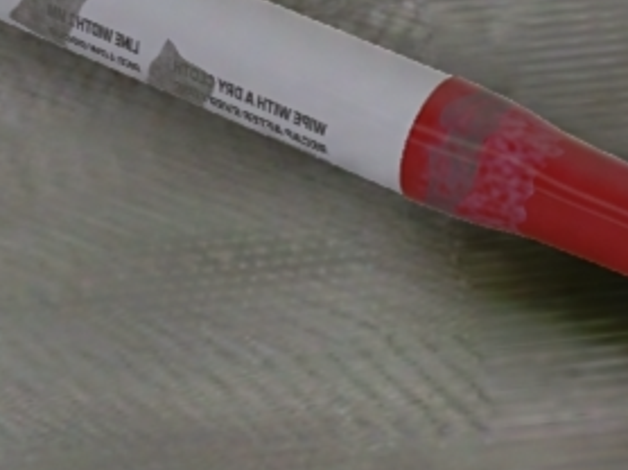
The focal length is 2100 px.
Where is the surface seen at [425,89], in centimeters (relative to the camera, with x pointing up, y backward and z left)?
(1.5, -22.0, -1.2)

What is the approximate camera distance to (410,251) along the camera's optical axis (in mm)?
225

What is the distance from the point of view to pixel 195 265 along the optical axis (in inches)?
8.88

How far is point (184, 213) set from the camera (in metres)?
0.230

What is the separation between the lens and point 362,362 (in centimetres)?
21.6

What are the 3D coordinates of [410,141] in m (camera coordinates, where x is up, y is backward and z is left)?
(0.010, -0.218, -0.010)

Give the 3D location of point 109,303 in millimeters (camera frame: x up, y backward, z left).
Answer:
(-7, -223, 22)

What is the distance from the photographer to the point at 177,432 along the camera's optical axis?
21.2cm

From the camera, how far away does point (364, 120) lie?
0.724 ft

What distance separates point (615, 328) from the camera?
0.709 ft

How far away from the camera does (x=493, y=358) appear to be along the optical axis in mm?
215

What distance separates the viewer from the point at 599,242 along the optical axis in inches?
8.35
